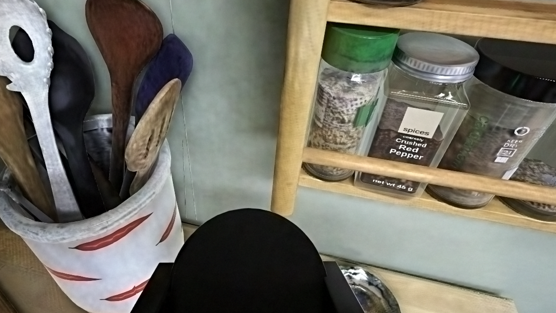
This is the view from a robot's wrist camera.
* **the slotted wooden spoon located at (152, 127) L/R of the fingertips:** left
* **the utensil located at (1, 1) left-right offset relative to the gripper (centimetres):** left by 19.4
* **Tool tip up/down in camera frame to the dark brown spoon located at (122, 37):** up
* **remaining stroke from fingertips to the slotted wooden spoon located at (152, 127) (centimetres):** 9.0
* **the dark brown spoon located at (122, 37) horizontal side vs hand:** left
* **EE vertical move in image to aim at the utensil located at (1, 1):** up
